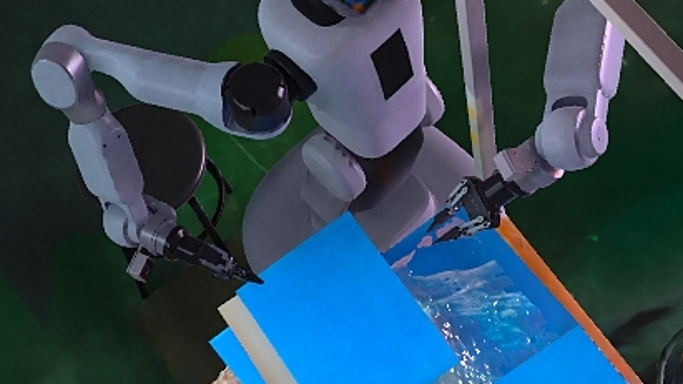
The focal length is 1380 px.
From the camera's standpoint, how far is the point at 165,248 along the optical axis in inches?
99.02

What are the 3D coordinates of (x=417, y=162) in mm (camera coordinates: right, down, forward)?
(178, -69, 3211)

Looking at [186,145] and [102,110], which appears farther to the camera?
[186,145]

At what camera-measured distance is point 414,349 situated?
2368 millimetres

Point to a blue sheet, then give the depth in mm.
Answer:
(358,373), 2375 mm

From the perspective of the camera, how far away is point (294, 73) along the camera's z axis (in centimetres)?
227.5

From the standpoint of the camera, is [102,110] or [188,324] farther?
[188,324]

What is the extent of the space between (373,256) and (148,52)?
0.531 metres

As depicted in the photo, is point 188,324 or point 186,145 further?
point 188,324

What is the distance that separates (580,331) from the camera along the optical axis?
2.311 metres

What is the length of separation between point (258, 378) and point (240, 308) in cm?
14.0

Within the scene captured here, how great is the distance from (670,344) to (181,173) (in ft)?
3.724

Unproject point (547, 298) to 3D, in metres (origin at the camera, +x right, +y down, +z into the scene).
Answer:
(0.374, 0.193, 2.489)

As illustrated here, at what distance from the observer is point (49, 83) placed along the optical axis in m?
2.337

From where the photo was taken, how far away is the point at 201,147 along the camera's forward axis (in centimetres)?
309.8

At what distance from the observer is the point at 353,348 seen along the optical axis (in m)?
2.393

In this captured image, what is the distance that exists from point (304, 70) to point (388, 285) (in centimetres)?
41.6

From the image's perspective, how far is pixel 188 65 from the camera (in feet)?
7.555
